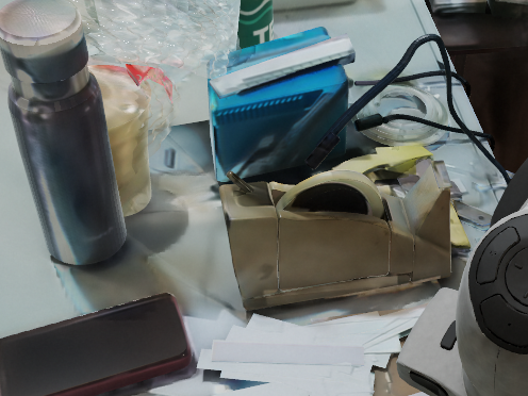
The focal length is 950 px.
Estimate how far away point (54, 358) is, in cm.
77.6
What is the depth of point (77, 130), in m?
0.761
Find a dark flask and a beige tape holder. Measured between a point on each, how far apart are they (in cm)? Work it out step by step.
Dark flask: at (73, 204), depth: about 81.1 cm
Beige tape holder: at (409, 241), depth: about 84.6 cm
Gap in the image plane: about 28.9 cm
Depth gap = 84.6 - 81.1 = 3.5 cm
Total distance = sqrt(gap in the image plane^2 + depth gap^2) = sqrt(28.9^2 + 3.5^2) = 29.1 cm
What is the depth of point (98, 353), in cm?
78.1
